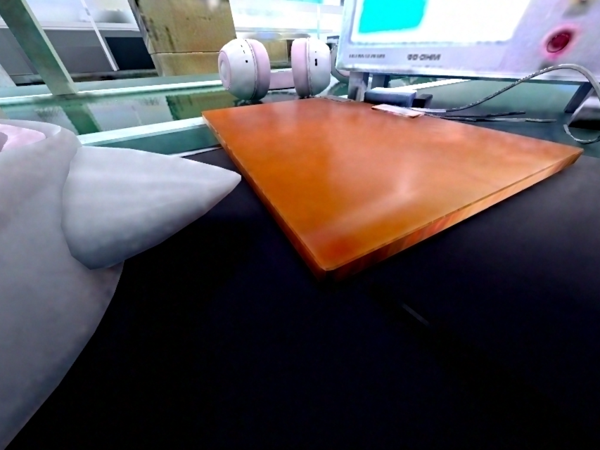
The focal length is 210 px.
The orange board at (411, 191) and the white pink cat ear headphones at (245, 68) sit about 0.342 m from each other.
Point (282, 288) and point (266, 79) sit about 0.376 m from each other.
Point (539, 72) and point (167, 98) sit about 0.555 m from each other.
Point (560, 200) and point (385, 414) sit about 0.131 m from each other.
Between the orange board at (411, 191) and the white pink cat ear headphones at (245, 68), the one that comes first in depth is the orange board.
